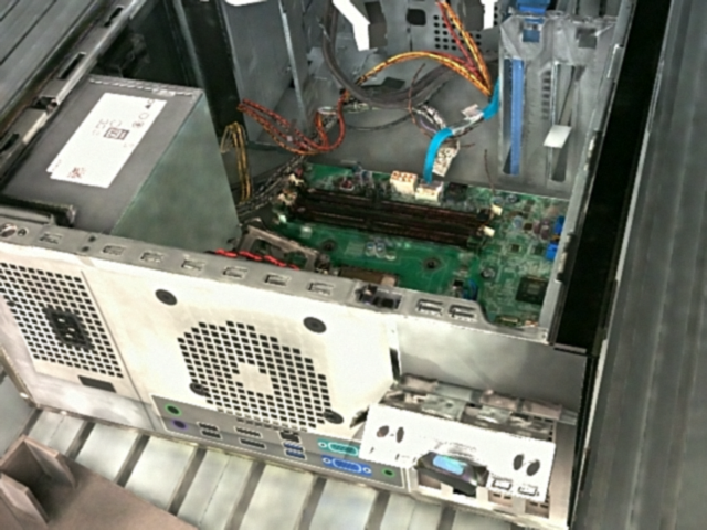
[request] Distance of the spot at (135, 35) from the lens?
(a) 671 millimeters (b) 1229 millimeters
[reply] a
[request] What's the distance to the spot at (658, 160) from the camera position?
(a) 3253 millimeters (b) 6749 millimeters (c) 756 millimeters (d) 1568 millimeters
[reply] c
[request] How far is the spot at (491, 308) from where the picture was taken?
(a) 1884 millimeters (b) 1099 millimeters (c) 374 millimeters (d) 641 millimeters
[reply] d
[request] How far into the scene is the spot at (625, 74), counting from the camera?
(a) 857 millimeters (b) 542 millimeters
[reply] b
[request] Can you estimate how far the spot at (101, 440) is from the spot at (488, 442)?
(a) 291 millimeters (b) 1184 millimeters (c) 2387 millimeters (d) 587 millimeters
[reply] a
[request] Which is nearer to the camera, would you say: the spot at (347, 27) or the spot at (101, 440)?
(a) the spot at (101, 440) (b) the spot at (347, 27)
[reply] a
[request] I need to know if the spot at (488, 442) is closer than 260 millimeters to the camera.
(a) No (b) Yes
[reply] a
